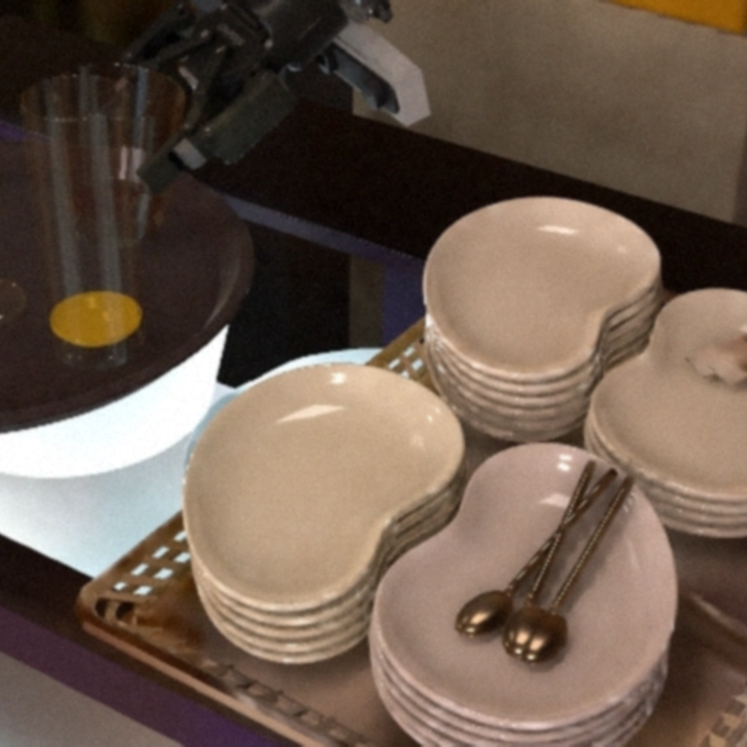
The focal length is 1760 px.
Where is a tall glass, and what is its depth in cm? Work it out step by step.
Position in the image: (75, 228)
Opposite edges: (72, 74), (96, 369)
Apparent size = √((96 - 72)² + (369 - 74)²) = 296 px
Actual size ≈ 17.3 cm
Depth = focal length × actual size / apparent size = 1760 × 17.3 / 296 = 102.9 cm
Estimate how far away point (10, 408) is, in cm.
102.2
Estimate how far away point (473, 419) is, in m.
0.97
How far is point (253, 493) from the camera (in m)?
0.89
